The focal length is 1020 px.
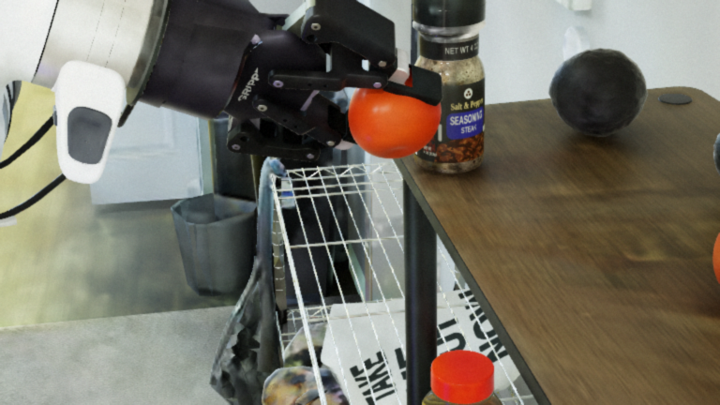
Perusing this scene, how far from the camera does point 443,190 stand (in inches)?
28.79

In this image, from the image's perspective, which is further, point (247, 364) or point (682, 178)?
point (247, 364)

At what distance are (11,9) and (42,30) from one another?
0.018 m

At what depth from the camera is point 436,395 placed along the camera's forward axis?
0.886m

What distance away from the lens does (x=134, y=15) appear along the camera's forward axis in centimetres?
53.0

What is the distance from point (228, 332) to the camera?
2056mm

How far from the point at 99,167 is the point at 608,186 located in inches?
14.28

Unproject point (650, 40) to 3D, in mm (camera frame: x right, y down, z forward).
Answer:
(357, -199, 1258)

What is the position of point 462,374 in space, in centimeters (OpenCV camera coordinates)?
(8.8, 14.8, 87.9)

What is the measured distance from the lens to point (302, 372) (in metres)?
1.780

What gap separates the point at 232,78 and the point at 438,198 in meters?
0.213

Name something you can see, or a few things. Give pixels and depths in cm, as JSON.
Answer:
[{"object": "orange red round fruit", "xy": [380, 124], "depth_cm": 60.6}]

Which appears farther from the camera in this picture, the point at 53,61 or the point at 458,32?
the point at 458,32

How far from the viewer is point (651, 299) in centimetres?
58.2

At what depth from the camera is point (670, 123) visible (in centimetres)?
84.0

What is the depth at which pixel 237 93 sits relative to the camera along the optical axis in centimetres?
60.3

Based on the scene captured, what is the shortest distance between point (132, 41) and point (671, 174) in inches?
16.12

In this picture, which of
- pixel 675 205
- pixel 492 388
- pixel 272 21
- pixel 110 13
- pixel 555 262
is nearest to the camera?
pixel 110 13
